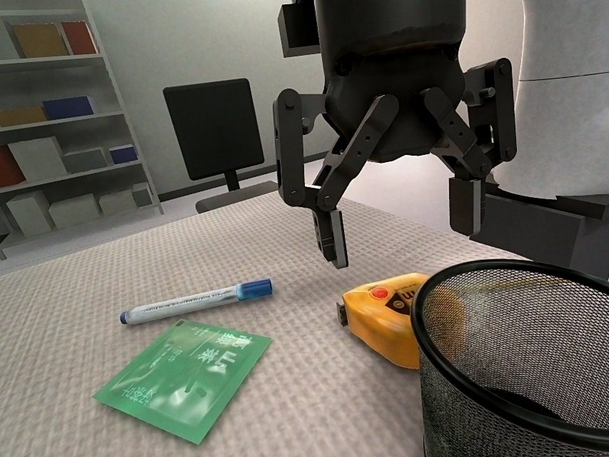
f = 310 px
The depth offset of the green packet at (179,382) relative to the black mesh pen holder at (515,423) is 5.2 inches.
Between point (575,121) and point (383,345), the lens is nearest to point (383,345).
The photo places point (362,126) at a depth of 6.2 inches.
The range from the camera to point (341,148) is 7.4 inches.
The scene depth at point (338,3) is 5.5 inches.
The scene depth at point (602,226) is 15.2 inches.
